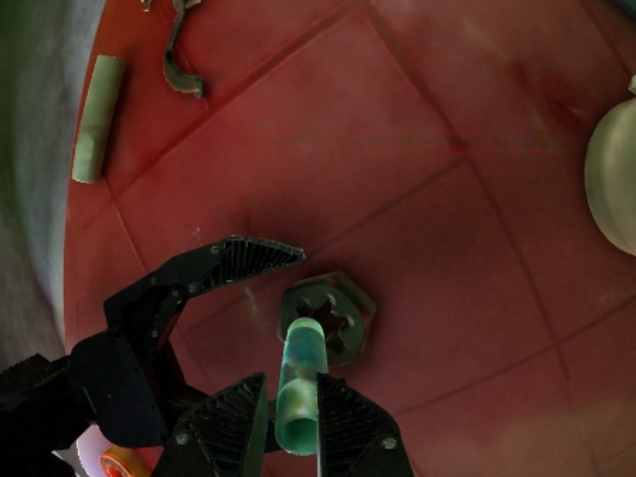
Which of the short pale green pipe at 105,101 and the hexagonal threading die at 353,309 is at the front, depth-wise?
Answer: The hexagonal threading die sits closer.
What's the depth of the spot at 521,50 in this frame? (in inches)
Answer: Maybe 7.0 inches.
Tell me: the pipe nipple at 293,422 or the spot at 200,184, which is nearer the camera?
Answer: Should be the pipe nipple at 293,422.
